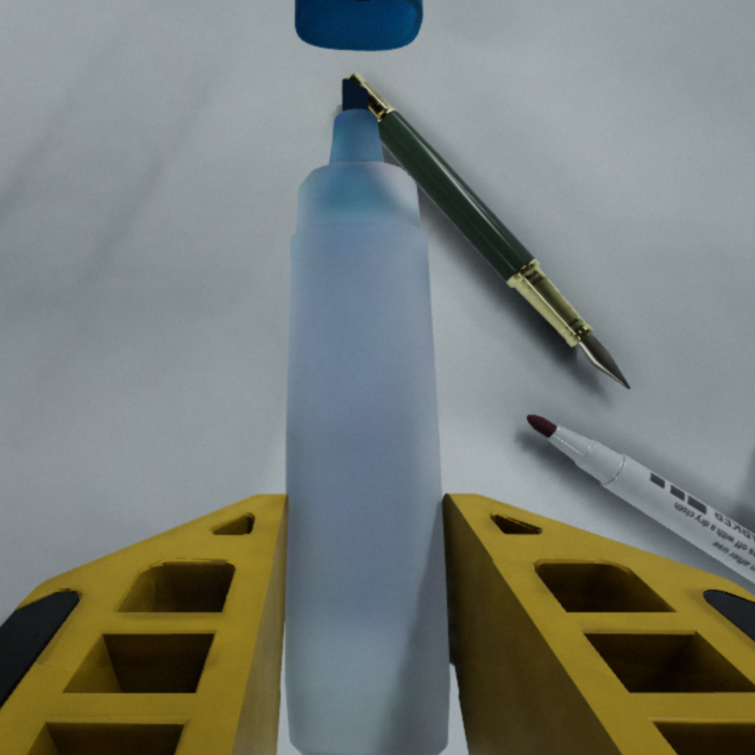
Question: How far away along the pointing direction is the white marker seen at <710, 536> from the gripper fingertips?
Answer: About 4.8 centimetres

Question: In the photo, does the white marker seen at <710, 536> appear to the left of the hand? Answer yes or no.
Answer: No

